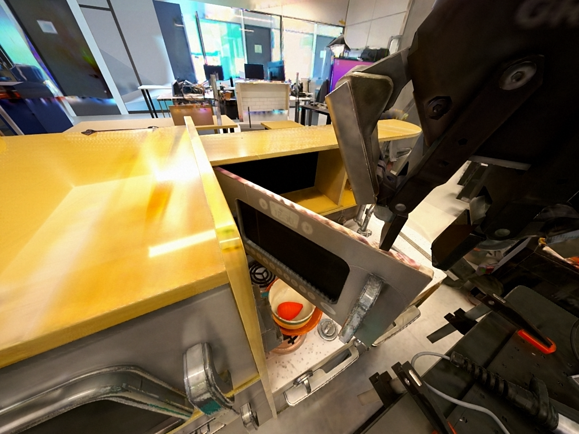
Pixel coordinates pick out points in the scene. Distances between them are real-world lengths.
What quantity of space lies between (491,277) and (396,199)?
1504 mm

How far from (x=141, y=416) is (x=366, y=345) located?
251mm

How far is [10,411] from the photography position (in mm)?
90

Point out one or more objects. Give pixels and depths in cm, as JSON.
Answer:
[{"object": "orange toy carrot", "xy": [287, 314], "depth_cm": 46.3}, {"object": "microwave door", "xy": [394, 280], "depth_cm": 16.3}]

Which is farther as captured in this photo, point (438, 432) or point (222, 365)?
point (438, 432)

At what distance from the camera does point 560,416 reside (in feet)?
0.73

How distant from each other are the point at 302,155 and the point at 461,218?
0.44 meters

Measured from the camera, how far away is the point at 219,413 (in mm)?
155

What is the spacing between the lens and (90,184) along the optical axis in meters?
0.17

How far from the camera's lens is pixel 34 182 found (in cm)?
17.0

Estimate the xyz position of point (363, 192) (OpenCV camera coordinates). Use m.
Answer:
(0.039, -0.013, 0.095)

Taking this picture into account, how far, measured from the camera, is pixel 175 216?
13.5 cm

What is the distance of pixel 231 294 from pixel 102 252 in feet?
0.26

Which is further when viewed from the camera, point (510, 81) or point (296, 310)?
point (296, 310)

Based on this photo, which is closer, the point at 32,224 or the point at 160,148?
the point at 32,224

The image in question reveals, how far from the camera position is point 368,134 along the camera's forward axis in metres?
0.08

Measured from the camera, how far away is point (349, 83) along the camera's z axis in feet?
0.23

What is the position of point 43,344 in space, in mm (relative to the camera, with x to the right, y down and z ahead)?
(-105, 54, 76)
